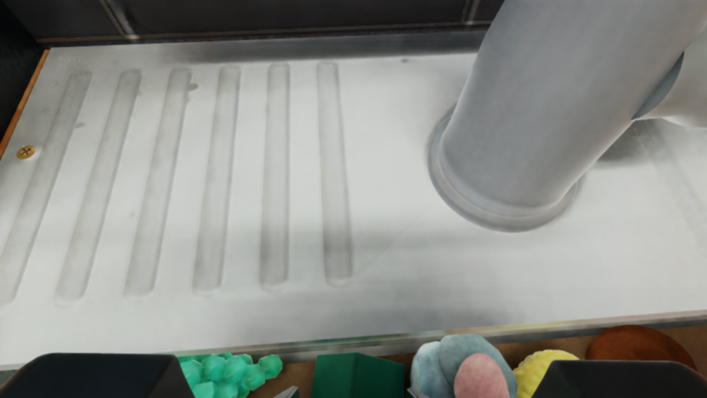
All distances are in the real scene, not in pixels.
<question>Give me the direct distance from pixel (507,61) to pixel (110,61). Roughly is fine.</question>
<answer>14 cm</answer>
<question>Under 13 cm from the camera, pixel (507,61)? (Y/N)</question>
<answer>Y</answer>
<question>Can you tell me whether pixel (110,61) or pixel (566,311) is closer to the camera?</question>
<answer>Pixel (566,311)</answer>
<question>What's the z-distance of pixel (557,65) from the camera? Roughly is fine.</question>
<answer>7 cm</answer>
<question>Can you tell how far pixel (483,27) is from the camera? Roughly is fine.</question>
<answer>15 cm</answer>
<question>Need depth of pixel (692,163) from the camera. Roughly is fine.</question>
<answer>12 cm</answer>
